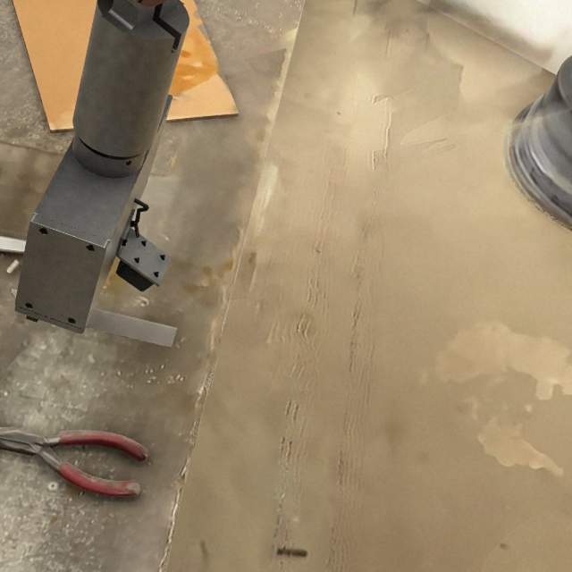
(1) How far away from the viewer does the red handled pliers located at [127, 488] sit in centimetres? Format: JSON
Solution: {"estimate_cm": 63}
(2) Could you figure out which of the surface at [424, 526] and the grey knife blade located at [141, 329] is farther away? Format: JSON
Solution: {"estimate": "surface at [424, 526]"}
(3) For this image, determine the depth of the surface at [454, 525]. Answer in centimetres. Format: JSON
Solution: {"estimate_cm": 176}
